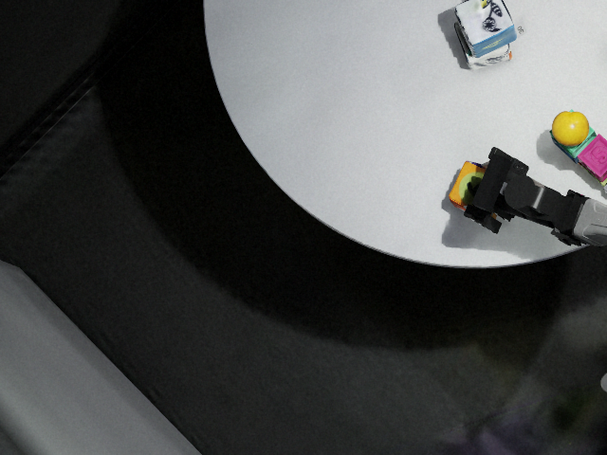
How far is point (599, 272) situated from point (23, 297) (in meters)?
1.156

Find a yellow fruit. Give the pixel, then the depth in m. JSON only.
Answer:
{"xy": [567, 121], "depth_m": 4.028}

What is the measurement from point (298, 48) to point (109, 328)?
991 millimetres

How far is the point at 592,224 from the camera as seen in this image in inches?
152.77

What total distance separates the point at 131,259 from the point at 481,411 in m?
0.800

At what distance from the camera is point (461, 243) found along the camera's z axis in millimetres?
4249

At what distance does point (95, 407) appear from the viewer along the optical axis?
4453 millimetres

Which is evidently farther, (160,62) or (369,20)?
(160,62)

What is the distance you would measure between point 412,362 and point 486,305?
189mm

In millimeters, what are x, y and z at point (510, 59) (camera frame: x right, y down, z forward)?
(360, -293, 4254)

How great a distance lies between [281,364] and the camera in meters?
5.017

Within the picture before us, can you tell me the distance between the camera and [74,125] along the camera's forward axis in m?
5.176

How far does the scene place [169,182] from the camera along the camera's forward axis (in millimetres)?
5119

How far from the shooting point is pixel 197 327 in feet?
16.605

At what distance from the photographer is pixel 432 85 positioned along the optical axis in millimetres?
4299

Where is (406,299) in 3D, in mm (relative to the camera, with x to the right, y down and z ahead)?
(210, 146, 4991)

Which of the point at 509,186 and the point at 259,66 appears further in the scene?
the point at 259,66

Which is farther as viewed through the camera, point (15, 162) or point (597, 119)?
point (15, 162)
